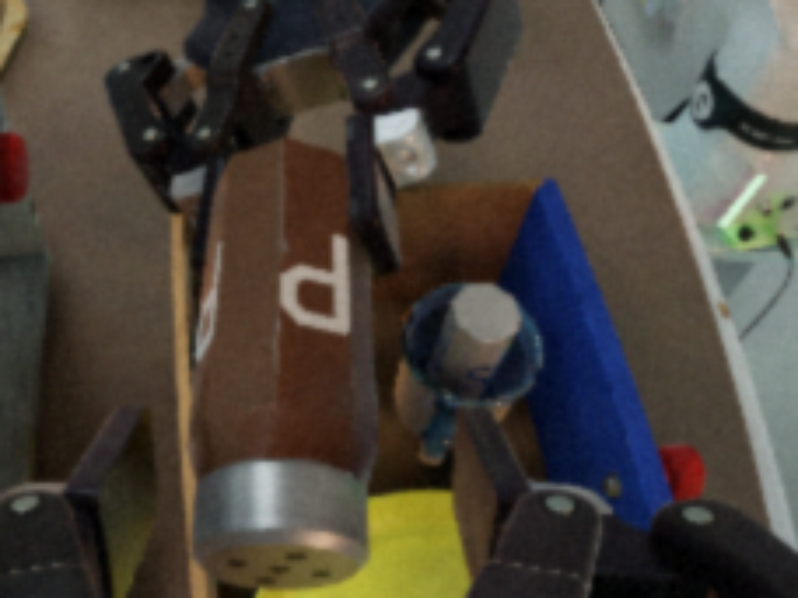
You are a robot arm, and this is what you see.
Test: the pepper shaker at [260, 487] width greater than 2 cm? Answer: Yes
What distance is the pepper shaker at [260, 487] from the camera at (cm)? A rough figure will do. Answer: 13 cm
